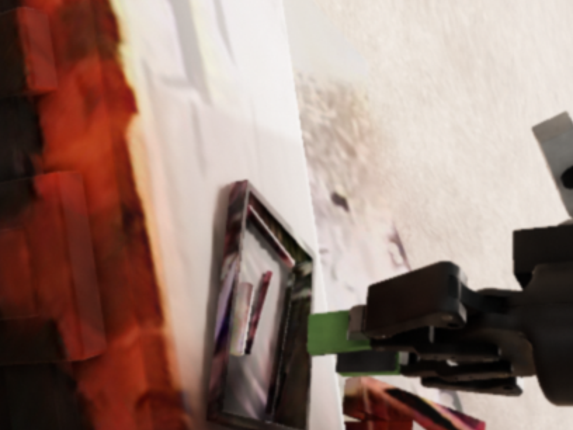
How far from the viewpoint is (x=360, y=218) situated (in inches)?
46.19

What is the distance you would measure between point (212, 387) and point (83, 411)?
0.217ft

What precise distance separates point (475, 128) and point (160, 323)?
1.44 meters

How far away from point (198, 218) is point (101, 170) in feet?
0.21

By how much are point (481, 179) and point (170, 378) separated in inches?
55.73

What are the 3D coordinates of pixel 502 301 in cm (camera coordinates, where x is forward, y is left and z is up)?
(43.4, -10.8, -4.3)

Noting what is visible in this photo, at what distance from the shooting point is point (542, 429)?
6.383 ft

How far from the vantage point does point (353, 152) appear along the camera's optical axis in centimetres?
118.1

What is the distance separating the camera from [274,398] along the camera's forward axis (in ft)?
1.61

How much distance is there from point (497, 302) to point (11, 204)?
9.66 inches

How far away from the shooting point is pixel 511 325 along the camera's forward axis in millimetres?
425

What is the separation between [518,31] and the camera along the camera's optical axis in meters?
2.29

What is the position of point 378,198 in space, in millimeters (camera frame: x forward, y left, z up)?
(1242, -132, 23)

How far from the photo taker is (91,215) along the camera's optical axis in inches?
16.56

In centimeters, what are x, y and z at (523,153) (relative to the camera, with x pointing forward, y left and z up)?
(213.9, -58.5, 15.1)

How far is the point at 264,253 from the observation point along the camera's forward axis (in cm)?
51.2

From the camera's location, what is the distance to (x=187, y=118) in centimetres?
46.2

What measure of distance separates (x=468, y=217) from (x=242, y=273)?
121.1cm
